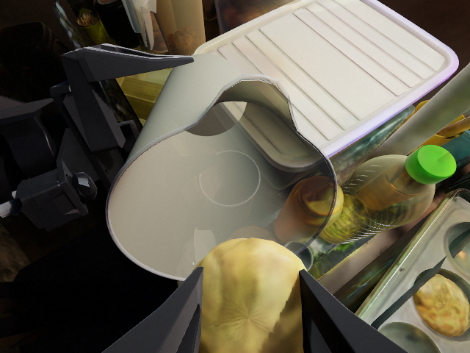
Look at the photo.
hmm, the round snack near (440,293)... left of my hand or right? right
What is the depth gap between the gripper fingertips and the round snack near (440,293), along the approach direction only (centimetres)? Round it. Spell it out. ten centimetres
